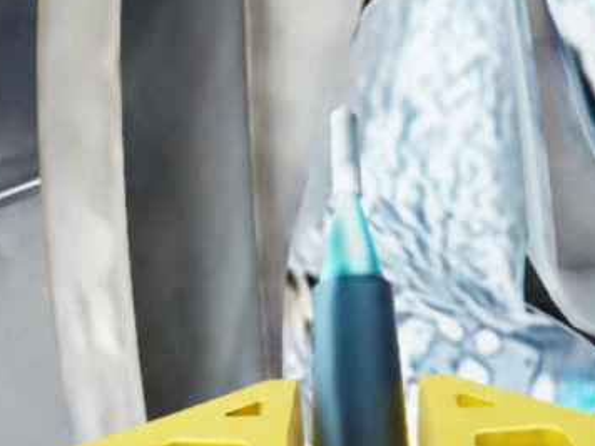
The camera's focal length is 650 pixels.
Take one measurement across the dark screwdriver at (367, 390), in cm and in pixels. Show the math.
Real size ~ 1.3 cm
Edges: (312, 393), (404, 388)
Apparent size = sqrt((404 - 312)**2 + (393 - 388)**2) = 92 px
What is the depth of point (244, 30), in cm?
22.7
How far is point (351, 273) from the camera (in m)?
0.095
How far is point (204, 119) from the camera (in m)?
0.174
